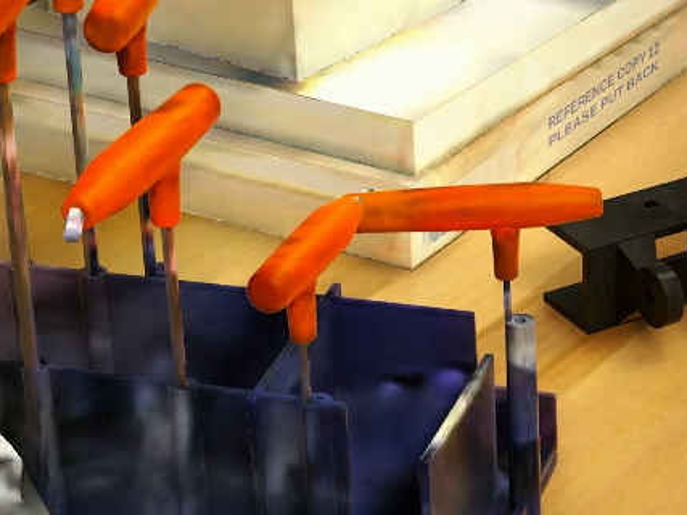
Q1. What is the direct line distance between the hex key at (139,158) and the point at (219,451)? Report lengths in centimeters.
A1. roughly 10.5 centimeters

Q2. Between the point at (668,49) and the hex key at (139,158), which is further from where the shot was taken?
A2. the point at (668,49)

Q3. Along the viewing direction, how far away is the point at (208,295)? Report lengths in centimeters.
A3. roughly 74.6 centimeters

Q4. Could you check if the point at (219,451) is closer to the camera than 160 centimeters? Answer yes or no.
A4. yes

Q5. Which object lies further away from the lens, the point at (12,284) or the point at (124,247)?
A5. the point at (124,247)

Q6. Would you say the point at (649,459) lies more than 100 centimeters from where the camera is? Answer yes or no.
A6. no

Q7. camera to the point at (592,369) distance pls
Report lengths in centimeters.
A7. roughly 83.0 centimeters

